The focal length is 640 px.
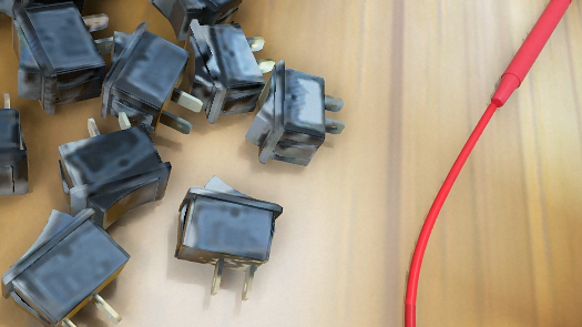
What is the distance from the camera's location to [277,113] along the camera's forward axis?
0.153 meters

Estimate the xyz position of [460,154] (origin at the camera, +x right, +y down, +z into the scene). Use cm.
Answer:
(4.9, -0.3, 18.0)

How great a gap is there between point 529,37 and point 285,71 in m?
0.094

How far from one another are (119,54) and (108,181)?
3.3cm

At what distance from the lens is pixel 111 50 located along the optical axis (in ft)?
0.526

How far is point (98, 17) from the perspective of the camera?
0.159 metres

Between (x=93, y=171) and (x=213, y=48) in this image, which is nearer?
(x=93, y=171)

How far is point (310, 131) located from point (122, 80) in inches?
1.76

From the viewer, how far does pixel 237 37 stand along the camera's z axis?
16.3cm

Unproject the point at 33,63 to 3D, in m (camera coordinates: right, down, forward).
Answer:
(-0.056, -0.022, 0.144)

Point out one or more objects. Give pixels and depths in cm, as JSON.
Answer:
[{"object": "red lead wire", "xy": [415, 263], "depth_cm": 15.9}]

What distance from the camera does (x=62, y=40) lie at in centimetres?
14.8

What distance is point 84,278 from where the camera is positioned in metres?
0.126

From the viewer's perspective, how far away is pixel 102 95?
14.8 centimetres

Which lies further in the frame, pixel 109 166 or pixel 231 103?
pixel 231 103

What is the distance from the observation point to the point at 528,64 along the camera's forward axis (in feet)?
0.652

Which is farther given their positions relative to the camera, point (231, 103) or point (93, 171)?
point (231, 103)
